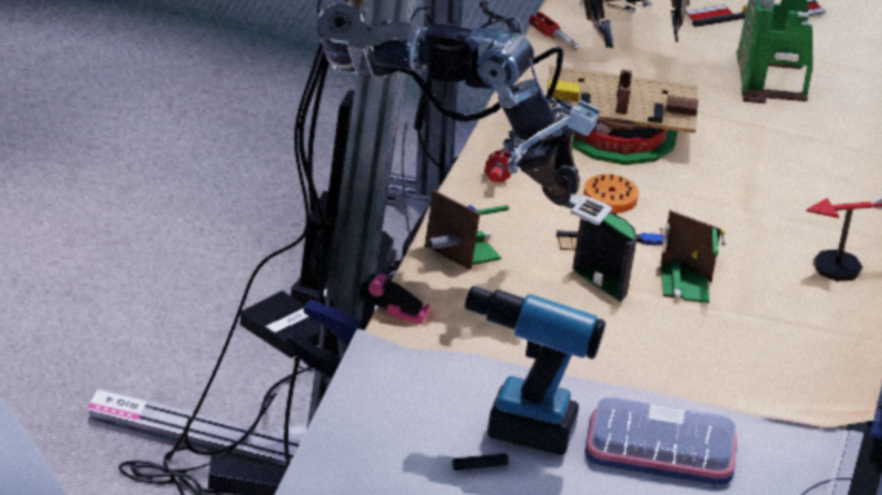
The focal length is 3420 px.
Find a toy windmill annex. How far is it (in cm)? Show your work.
Pixel: (688, 272)
Edge pixels: (683, 298), (698, 220)
Apparent span = sqrt((698 - 683)**2 + (298 - 220)**2) = 79 px
Actual span ~ 10.7 cm
Distance = focal length * actual span / apparent span = 3420 * 10.7 / 79 = 463.2 cm
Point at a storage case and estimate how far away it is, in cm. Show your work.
Pixel: (628, 426)
Edge pixels: (587, 428), (736, 453)
Apparent span = sqrt((736 - 587)**2 + (453 - 428)**2) = 151 px
Actual span ~ 19.1 cm
Distance = focal length * actual span / apparent span = 3420 * 19.1 / 151 = 432.6 cm
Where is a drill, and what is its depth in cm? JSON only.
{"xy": [545, 429], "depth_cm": 427.7}
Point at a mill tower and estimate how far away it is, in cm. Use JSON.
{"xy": [787, 48], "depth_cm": 500.8}
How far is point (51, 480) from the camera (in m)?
4.548
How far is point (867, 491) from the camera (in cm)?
431.6
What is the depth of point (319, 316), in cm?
454.0
